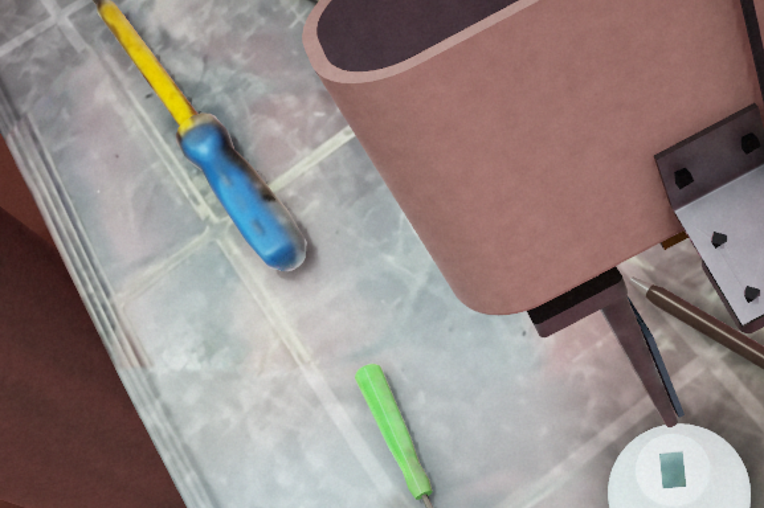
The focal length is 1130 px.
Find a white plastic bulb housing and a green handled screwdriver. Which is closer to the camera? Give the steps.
White plastic bulb housing: pixel (694, 507), depth ≈ 42.5 cm
Green handled screwdriver: pixel (384, 408), depth ≈ 49.7 cm
Depths: 42.5 < 49.7
Closer to the camera: white plastic bulb housing
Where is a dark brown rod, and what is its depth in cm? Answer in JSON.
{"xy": [670, 299], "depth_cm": 49.1}
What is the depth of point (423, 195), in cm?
26.0
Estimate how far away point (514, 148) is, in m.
0.254
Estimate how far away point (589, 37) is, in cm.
24.1
